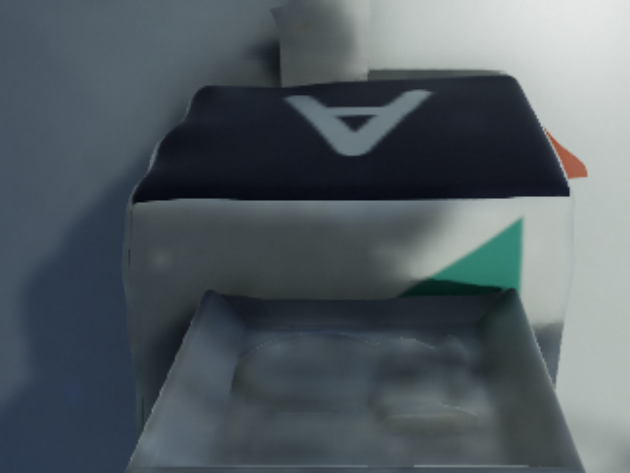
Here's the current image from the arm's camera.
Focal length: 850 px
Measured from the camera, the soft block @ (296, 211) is 138 millimeters away.
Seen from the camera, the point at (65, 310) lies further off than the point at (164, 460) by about 137 millimeters.
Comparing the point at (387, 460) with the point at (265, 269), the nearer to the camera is the point at (387, 460).
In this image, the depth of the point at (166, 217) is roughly 142 millimeters.
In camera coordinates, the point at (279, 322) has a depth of 142 millimeters.
